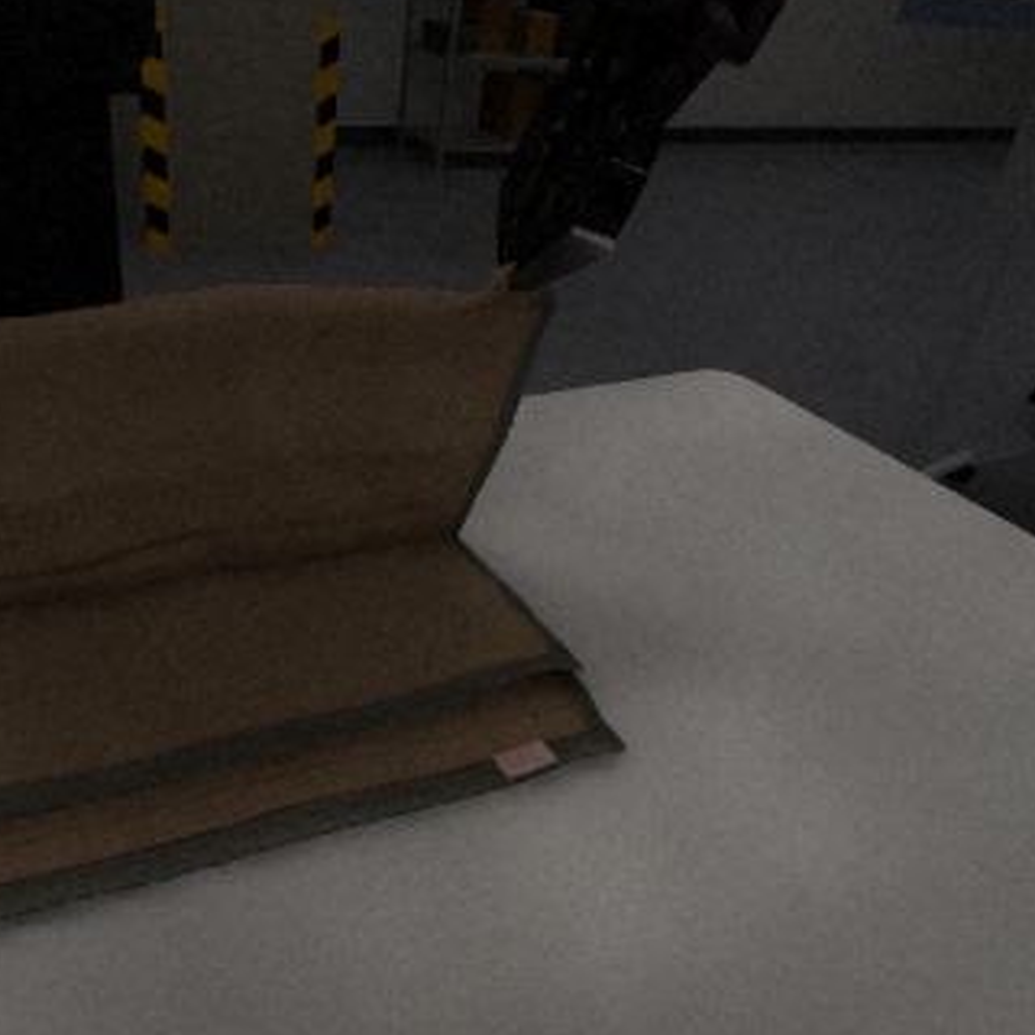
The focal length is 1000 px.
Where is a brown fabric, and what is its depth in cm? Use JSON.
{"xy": [295, 616], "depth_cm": 57.7}
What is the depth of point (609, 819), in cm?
47.4
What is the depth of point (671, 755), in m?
0.515
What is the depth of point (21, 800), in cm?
44.6
